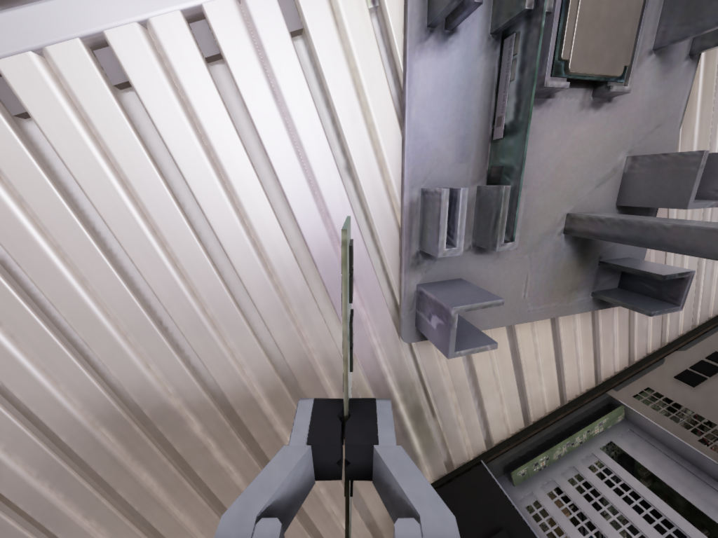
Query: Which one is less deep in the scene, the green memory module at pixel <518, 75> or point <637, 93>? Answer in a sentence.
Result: The green memory module at pixel <518, 75> is closer to the camera.
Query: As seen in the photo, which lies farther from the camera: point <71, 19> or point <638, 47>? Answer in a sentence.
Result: Point <638, 47> lies farther out.
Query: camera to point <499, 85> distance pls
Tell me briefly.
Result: 15.1cm.
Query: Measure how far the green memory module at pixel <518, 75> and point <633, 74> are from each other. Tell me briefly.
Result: Best guess: 8.4cm.
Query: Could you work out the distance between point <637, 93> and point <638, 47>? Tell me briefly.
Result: About 3.2cm, straight-line.
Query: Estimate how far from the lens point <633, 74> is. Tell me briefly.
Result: Estimated at 16.4cm.
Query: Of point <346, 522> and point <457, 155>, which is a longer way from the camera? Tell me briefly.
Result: Farther: point <457, 155>
